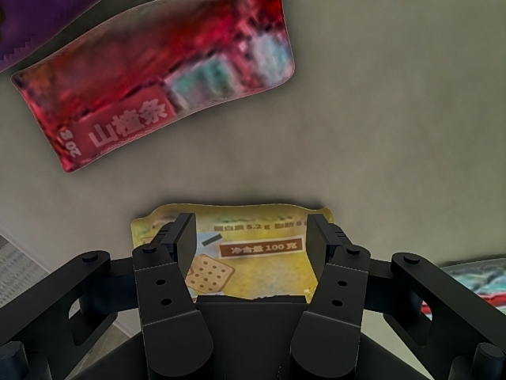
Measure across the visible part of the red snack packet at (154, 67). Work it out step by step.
Real size ~ 15.7 cm
Endpoints: (35, 118), (283, 14)
Apparent size = sqrt((283 - 35)**2 + (118 - 14)**2) = 269 px
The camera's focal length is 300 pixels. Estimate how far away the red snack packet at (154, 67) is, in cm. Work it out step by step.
Distance from the camera = focal length * real size / apparent size = 300 * 15.7 / 269 = 17.5 cm
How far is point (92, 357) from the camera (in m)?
1.02
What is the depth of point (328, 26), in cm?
16.9
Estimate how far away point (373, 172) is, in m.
0.21
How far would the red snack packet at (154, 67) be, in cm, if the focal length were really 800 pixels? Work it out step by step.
Distance from the camera = focal length * real size / apparent size = 800 * 15.7 / 269 = 46.7 cm
